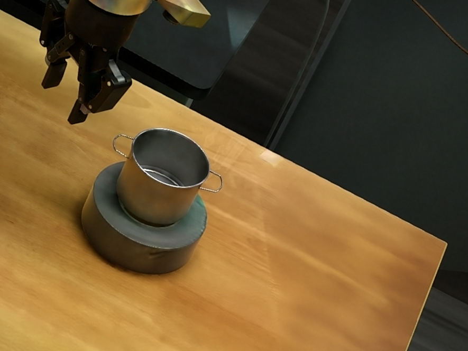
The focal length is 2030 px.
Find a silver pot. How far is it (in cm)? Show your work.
Pixel: (175, 163)
Opposite edges: (120, 199), (195, 142)
Apparent size = √((195 - 120)² + (199 - 142)²) = 94 px
Real size ≈ 11.2 cm
Distance from the camera = focal length · real size / apparent size = 2030 · 11.2 / 94 = 241.9 cm
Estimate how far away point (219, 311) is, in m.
2.36
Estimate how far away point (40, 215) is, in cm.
236.3
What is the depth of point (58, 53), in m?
2.25
